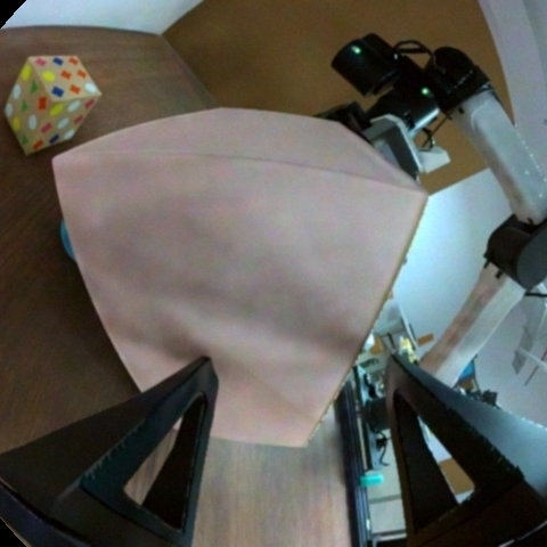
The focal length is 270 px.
* **lateral gap from the gripper to the surface at 169,447 (cm; count right as positive):** -9
* **side offset from the gripper to the multicoloured puzzle cube (cm; use signs: + is right):** -18
* **closest to end effector among the surface at 80,75 and the surface at 33,203:** surface at 33,203
